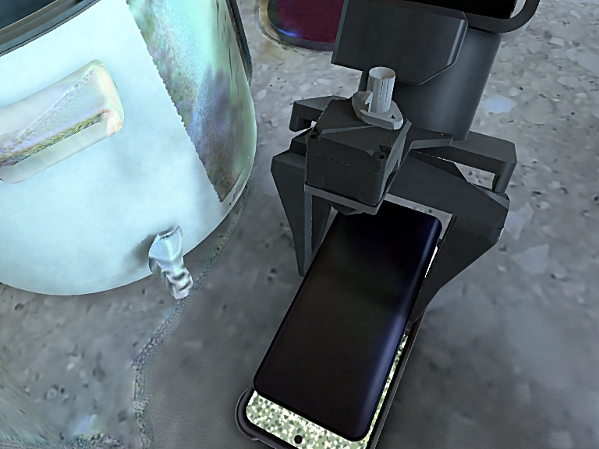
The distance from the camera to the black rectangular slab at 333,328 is 246 mm.
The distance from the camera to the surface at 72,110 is 173 mm.
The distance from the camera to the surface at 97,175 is 223 mm.
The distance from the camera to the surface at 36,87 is 178 mm.
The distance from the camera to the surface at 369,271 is 262 mm.
